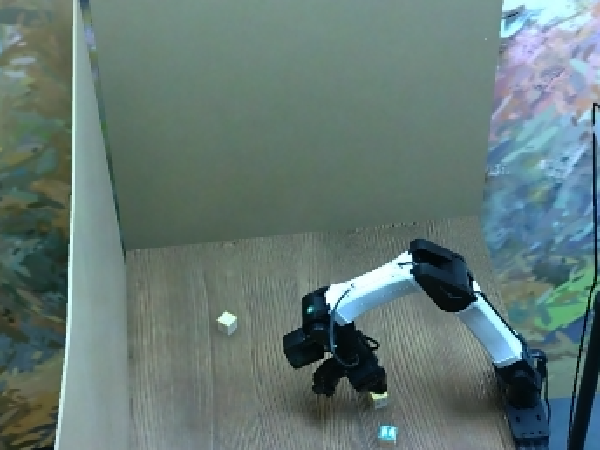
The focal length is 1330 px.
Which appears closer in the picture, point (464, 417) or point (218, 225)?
point (464, 417)

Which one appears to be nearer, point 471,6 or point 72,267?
point 72,267

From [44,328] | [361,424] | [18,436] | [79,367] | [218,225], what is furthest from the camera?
[18,436]

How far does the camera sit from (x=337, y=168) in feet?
9.537

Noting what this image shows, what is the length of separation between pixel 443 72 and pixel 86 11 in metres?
0.742

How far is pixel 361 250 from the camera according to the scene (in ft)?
9.787

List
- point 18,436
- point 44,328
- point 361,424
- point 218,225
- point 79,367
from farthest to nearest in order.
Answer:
point 18,436 → point 44,328 → point 218,225 → point 361,424 → point 79,367

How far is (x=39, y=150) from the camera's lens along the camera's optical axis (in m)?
2.799

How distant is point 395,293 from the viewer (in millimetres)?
2380

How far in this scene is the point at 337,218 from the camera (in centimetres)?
301.0

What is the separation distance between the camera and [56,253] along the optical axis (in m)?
3.009

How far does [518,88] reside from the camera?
111.96 inches

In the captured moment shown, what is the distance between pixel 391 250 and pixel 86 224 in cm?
98.4

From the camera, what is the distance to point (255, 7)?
8.526 ft

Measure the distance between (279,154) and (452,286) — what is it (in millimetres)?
660

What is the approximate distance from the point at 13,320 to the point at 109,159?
54.6 cm

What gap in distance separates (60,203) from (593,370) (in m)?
1.276

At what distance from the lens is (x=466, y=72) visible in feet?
9.097

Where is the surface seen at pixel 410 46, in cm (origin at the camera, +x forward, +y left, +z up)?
(270.9, -22.4, 36.1)

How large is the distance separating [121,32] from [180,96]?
0.199 m

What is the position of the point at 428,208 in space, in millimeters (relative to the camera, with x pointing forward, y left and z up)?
(3024, -289, 37)

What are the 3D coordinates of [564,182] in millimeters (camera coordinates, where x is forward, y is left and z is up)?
(3050, -599, 97)

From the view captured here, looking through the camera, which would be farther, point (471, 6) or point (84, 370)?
point (471, 6)
